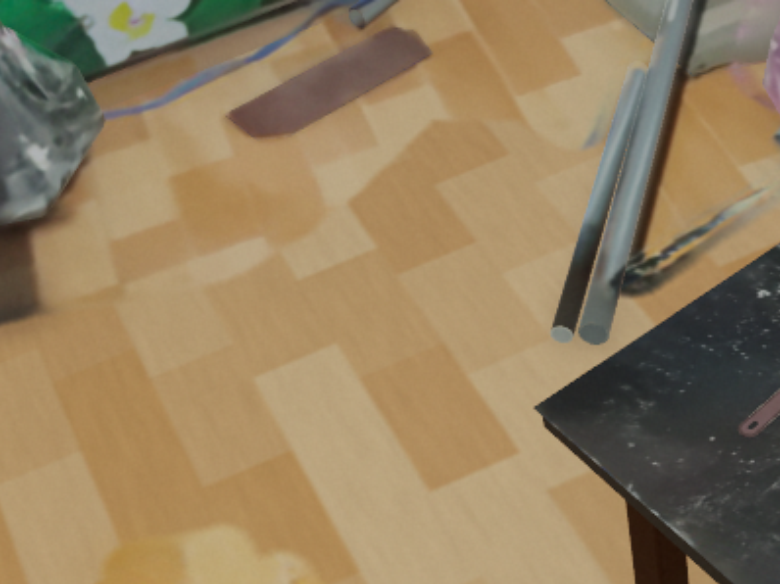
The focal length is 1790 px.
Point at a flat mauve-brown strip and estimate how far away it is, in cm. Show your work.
Pixel: (406, 49)
Edges: (246, 131), (421, 38)
Size in the image = sqrt((421 - 246)**2 + (131 - 38)**2) = 198 px
Physical size ~ 22.7 cm
Depth = focal length * physical size / size in the image = 1790 * 22.7 / 198 = 205.2 cm
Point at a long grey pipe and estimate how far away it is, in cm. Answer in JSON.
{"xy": [671, 44], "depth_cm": 183.0}
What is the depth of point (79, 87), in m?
1.929
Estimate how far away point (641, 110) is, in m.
1.764
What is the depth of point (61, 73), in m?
1.915
